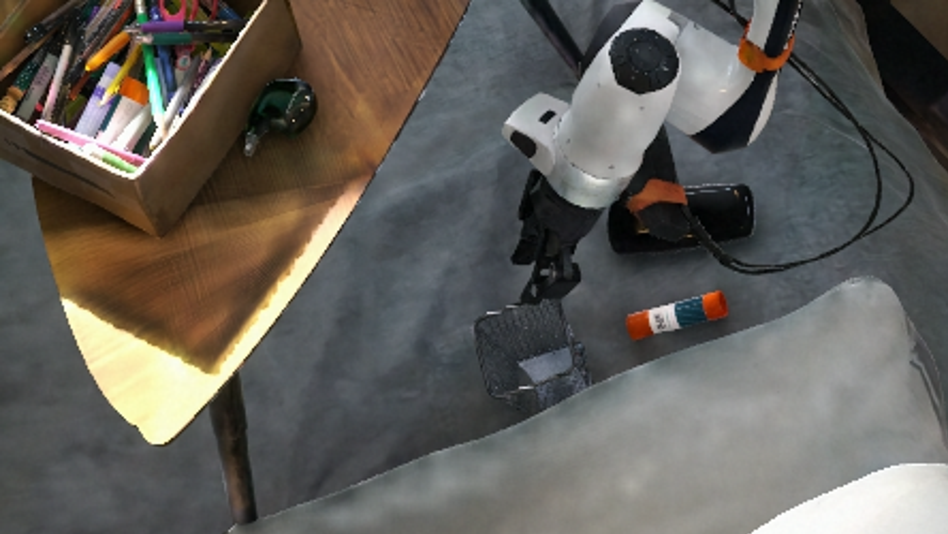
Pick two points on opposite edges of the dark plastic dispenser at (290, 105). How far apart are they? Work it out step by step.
True size ≈ 6.8 cm
Opposite edges: (245, 124), (315, 96)
Size in pixels = √((315 - 245)² + (124 - 96)²) = 75 px
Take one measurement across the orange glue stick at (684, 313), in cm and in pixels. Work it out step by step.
True size ≈ 8.2 cm
Opposite edges: (649, 323), (725, 302)
Size in pixels = √((725 - 649)² + (323 - 302)²) = 79 px
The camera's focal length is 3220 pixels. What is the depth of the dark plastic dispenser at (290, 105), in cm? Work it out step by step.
Distance from the camera = focal length · true size / size in pixels = 3220 · 6.8 / 75 = 291.9 cm
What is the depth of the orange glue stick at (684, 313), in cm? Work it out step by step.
Distance from the camera = focal length · true size / size in pixels = 3220 · 8.2 / 79 = 334.2 cm
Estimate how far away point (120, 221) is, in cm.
291.7
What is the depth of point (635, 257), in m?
3.413
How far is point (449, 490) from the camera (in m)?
3.104
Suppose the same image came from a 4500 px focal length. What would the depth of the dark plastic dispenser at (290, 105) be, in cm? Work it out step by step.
Distance from the camera = focal length · true size / size in pixels = 4500 · 6.8 / 75 = 408.0 cm
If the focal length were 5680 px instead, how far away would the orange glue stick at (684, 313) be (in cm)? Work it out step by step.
Distance from the camera = focal length · true size / size in pixels = 5680 · 8.2 / 79 = 589.6 cm
